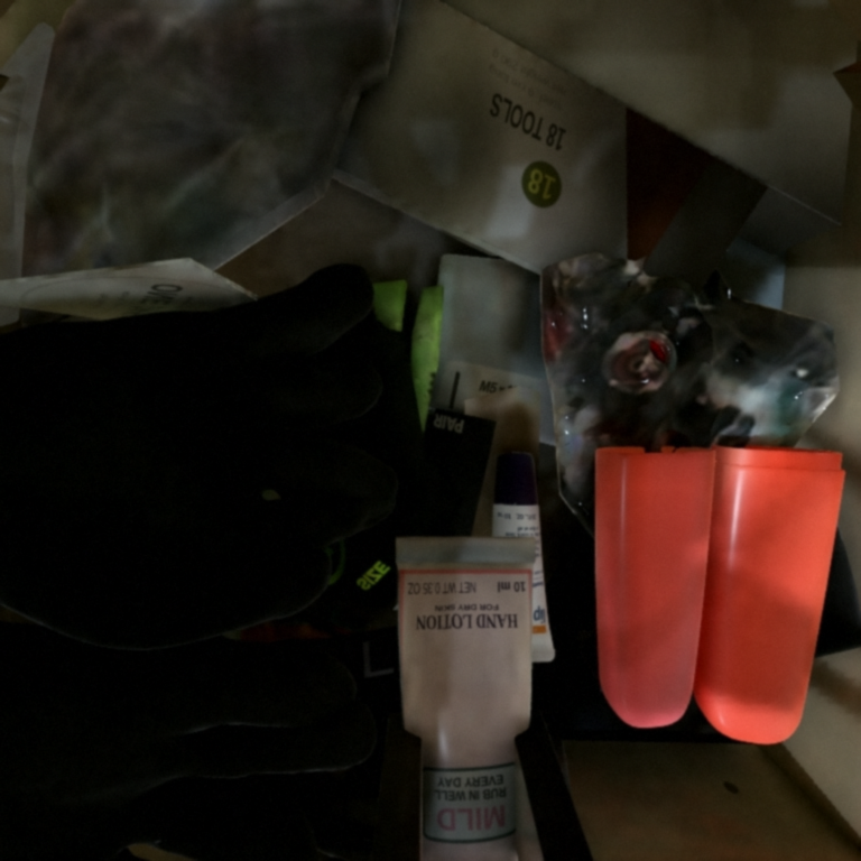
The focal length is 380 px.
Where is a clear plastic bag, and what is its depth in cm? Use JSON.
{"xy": [617, 340], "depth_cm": 15.6}
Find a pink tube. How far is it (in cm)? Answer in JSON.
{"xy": [473, 654], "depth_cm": 7.8}
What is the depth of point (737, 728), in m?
0.151
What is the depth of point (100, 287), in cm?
9.1
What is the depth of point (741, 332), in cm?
16.1
